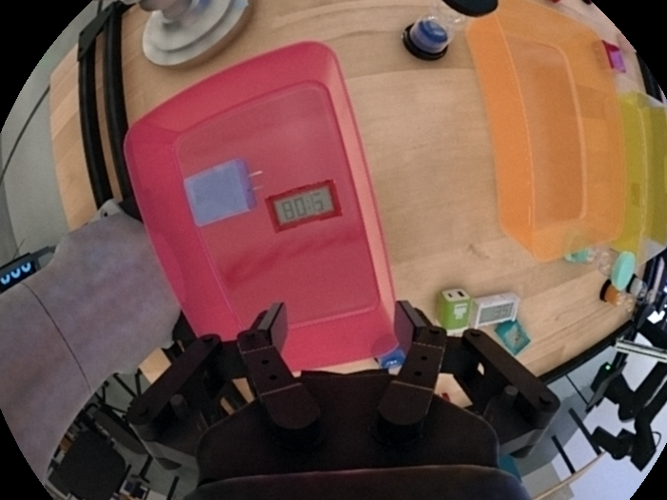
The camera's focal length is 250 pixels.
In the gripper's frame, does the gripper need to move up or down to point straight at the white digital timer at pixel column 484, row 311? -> Down.
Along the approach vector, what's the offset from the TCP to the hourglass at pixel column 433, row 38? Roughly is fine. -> About 0.04m.
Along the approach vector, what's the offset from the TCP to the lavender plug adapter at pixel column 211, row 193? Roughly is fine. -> About 0.07m.
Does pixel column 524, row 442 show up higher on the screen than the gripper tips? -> No.
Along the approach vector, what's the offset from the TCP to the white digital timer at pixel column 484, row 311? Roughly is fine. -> About 0.10m.
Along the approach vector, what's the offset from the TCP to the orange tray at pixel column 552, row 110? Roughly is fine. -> About 0.08m.
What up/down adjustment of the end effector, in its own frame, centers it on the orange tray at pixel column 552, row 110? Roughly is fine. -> Up 0.20m.
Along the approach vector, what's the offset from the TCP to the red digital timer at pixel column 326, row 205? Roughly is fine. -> About 0.08m.
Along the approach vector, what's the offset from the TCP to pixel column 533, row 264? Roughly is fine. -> About 0.11m.
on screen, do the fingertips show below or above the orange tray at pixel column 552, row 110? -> Below.
